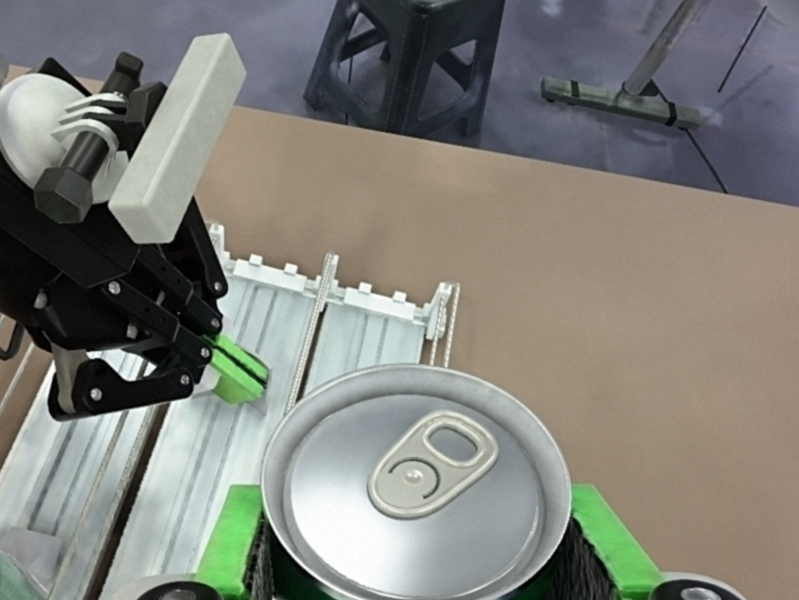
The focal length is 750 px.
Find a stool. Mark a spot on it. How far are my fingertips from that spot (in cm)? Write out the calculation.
Where the fingertips would meet: pixel (407, 530), depth ~ 14.1 cm
Stool: pixel (430, 16), depth ~ 142.0 cm
Ahead = object depth - fingertip depth = 142.0 - 14.1 = 127.9 cm
Right of the fingertips ~ 14.3 cm
Down from the fingertips ~ -67.7 cm
Straight-line distance = sqrt(ahead**2 + right**2 + down**2) = sqrt(127.9**2 + 14.3**2 + (-67.7)**2) = 145.4 cm
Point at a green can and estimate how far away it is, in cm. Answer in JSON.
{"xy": [411, 475], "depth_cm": 12.8}
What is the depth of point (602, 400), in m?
0.50
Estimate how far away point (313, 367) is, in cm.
46.3
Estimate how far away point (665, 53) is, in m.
1.80
